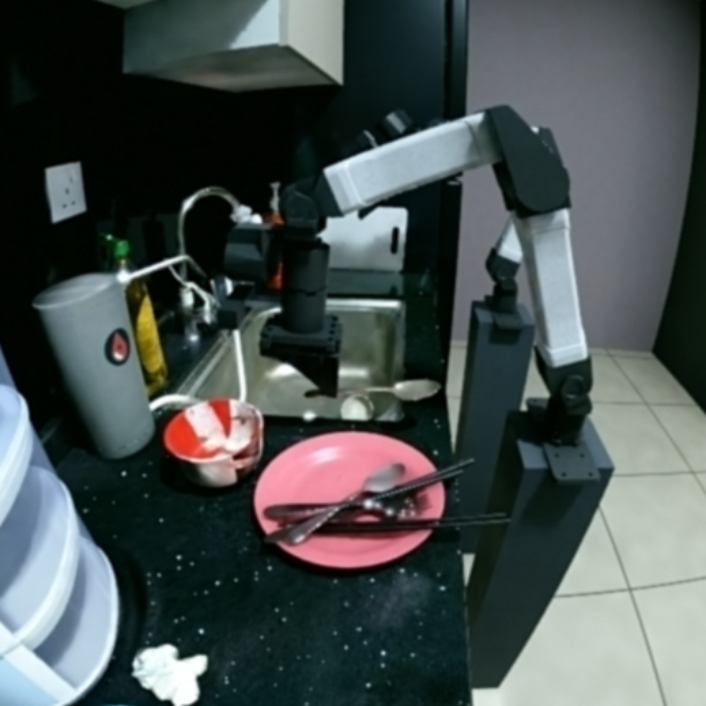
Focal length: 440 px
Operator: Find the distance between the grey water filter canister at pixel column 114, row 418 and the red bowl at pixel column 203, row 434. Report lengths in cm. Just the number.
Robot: 12.9
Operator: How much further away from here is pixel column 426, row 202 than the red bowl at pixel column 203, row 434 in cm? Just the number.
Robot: 72.0
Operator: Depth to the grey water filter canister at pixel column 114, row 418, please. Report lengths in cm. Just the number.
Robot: 54.7
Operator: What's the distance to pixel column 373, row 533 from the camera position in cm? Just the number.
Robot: 45.9
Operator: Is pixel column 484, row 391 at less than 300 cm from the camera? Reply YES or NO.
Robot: YES
